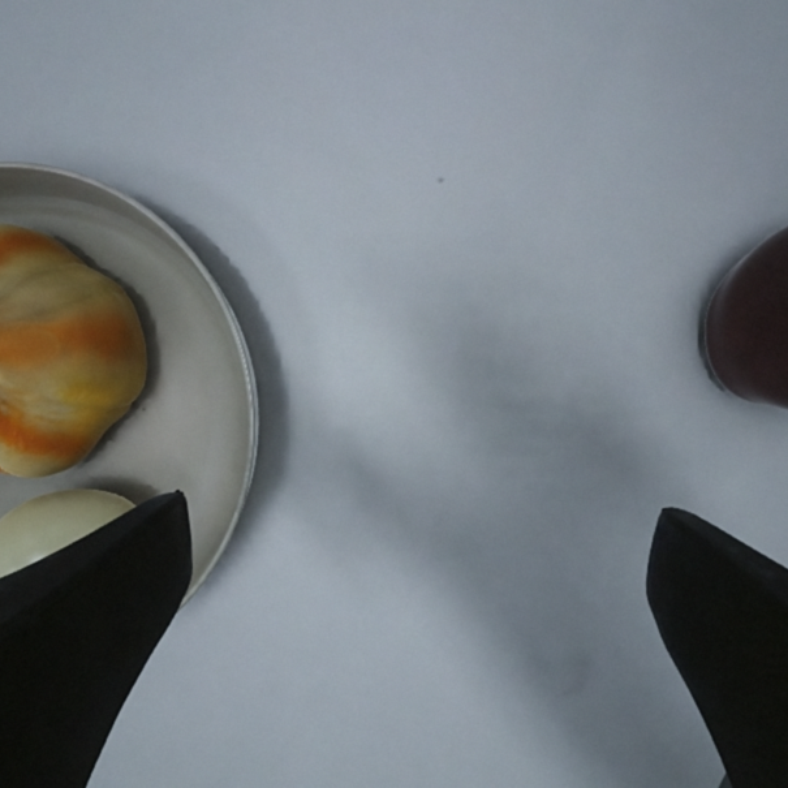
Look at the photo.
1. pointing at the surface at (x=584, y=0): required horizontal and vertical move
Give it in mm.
70 mm right, then 152 mm up
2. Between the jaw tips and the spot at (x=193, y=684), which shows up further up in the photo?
the jaw tips
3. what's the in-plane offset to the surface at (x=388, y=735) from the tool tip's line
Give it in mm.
8 mm left, then 160 mm down
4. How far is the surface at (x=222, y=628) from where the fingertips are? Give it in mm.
171 mm
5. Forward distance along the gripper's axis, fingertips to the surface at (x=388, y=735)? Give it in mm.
80 mm
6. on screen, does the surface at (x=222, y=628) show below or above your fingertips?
below
